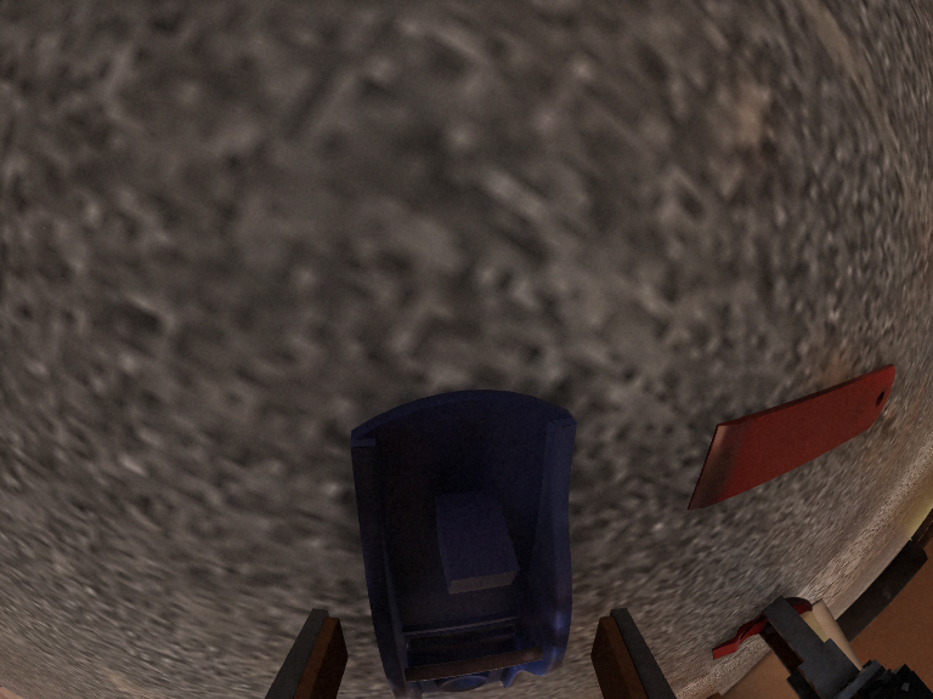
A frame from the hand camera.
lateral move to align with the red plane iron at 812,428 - Right 11 centimetres.
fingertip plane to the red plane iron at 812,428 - 3 centimetres.
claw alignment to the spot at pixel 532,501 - Right 1 centimetre; up 3 centimetres.
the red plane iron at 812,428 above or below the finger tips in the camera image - Above.
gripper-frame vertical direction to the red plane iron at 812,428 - Shift up.
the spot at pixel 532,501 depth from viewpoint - 8 centimetres.
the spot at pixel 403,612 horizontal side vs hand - Left.
